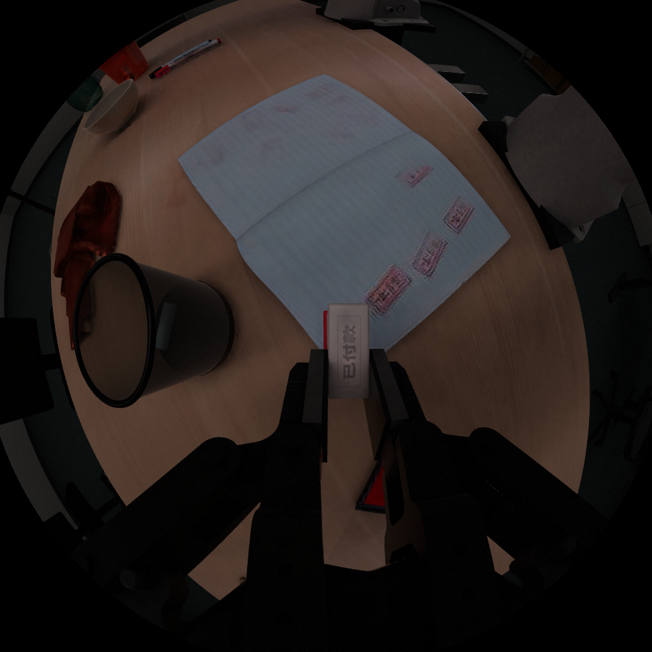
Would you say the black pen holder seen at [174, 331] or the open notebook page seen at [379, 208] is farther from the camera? The open notebook page.
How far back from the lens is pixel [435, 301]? 177mm.
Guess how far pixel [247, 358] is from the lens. 187mm.
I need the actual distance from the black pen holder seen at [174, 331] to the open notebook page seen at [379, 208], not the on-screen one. 172mm.
